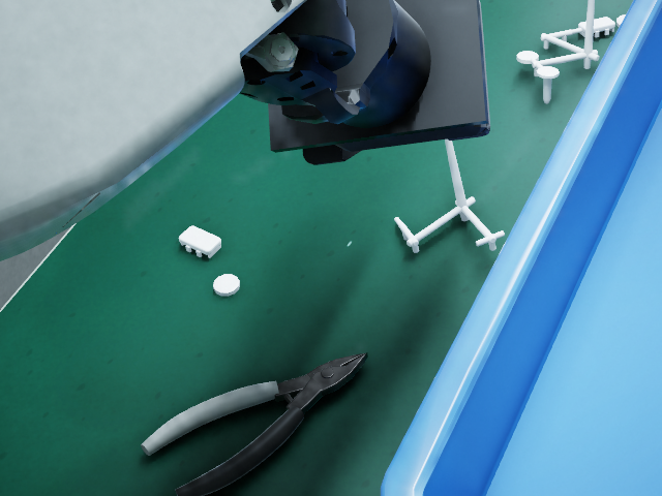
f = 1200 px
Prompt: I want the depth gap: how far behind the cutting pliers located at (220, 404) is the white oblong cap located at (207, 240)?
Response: 93 mm.

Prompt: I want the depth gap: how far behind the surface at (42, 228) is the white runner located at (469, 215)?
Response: 324 mm.

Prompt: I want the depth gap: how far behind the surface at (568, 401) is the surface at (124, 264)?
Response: 110 mm.

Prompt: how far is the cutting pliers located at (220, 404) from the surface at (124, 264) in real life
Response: 135 mm.

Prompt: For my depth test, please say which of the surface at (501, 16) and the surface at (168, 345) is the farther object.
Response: The surface at (501, 16).

